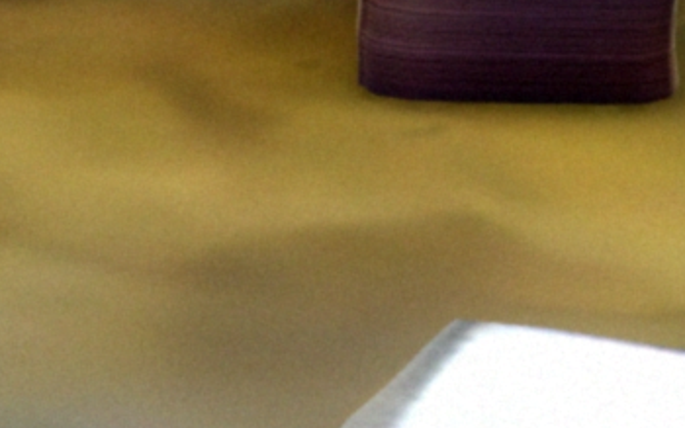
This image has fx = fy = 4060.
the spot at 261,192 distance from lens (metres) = 1.80
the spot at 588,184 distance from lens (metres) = 1.83
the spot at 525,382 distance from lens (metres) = 1.59
